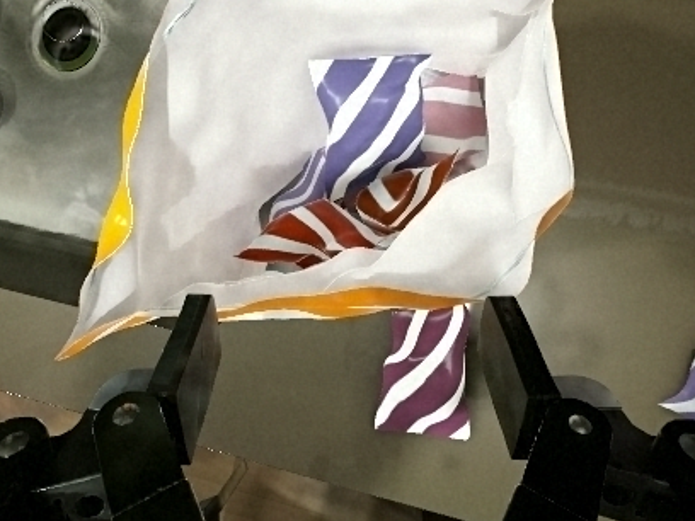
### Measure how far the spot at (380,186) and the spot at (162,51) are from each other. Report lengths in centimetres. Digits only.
20.0

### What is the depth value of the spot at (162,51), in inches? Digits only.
8.3

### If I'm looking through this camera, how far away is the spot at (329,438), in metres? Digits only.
0.474

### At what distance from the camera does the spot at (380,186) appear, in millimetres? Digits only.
382

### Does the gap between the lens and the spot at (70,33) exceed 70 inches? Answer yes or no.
No.

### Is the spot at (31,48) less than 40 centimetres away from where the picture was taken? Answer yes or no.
No.

